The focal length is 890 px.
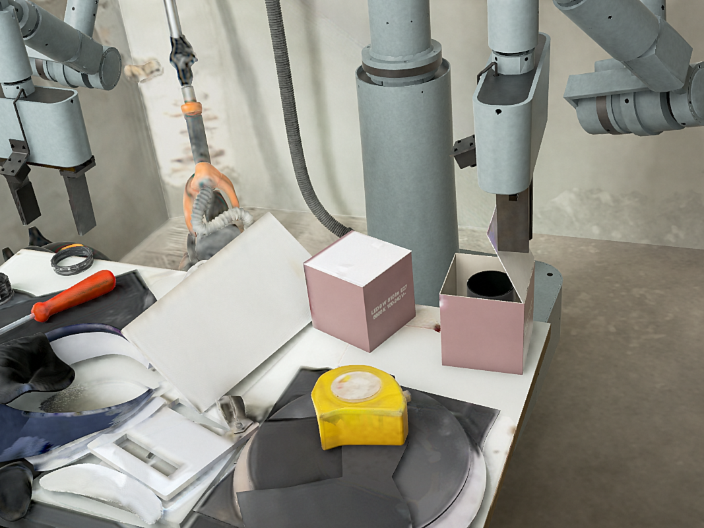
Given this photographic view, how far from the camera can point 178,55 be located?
238.3 cm

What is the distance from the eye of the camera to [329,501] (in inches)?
30.93

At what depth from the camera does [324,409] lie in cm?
83.4

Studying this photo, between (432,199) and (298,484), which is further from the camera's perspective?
(432,199)

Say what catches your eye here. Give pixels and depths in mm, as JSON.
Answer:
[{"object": "pink box", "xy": [498, 337], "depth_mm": 923}, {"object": "white board", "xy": [192, 336], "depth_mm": 950}, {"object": "blue headgear", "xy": [53, 437], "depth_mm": 884}, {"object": "dark grey ring", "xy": [75, 251], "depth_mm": 1233}, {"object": "long reach wall sander", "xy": [180, 53], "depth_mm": 2382}, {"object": "yellow tape measure", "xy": [353, 416], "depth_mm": 828}]

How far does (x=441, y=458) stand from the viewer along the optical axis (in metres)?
0.831

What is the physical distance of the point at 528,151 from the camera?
0.740 metres

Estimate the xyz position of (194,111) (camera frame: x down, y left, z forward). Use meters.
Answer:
(-0.420, 0.433, 2.460)

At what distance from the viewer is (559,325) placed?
1857mm

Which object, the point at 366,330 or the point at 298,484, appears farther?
the point at 366,330

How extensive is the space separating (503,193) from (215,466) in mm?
377

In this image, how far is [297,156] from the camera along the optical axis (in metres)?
2.583

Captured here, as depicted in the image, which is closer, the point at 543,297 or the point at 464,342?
the point at 464,342

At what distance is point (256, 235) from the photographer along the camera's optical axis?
3.490 ft

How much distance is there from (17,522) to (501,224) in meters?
0.537

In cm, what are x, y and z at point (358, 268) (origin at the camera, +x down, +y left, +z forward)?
(0.5, -0.7, 97.2)

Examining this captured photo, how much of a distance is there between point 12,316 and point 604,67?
771 millimetres

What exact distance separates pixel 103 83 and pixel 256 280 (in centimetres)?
49.8
